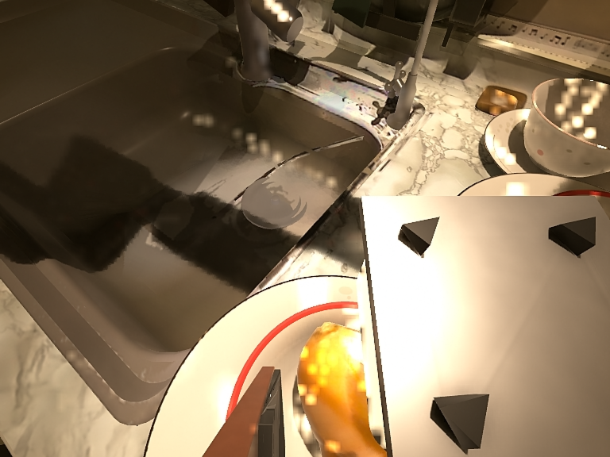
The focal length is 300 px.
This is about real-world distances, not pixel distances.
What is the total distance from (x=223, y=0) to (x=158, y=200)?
322 mm

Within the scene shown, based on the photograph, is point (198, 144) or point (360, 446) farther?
point (198, 144)

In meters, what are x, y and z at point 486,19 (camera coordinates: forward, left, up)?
(0.370, -0.222, 0.256)

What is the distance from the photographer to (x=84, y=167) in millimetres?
494

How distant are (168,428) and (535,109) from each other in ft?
1.232

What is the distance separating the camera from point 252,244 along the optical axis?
1.451 feet

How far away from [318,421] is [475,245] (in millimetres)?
138

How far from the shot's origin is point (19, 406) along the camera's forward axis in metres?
0.194

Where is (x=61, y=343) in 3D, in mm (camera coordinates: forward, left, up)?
(214, 173, -81)

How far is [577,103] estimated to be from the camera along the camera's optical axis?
1.029 feet

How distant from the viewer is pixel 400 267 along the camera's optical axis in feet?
0.099

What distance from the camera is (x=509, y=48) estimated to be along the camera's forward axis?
14.31 inches

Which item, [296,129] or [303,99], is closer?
[303,99]

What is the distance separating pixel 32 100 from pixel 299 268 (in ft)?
1.530

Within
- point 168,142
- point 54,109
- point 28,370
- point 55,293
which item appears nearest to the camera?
point 28,370

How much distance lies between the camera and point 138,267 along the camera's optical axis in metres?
0.414

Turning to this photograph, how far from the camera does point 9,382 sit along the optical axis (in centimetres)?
20.2
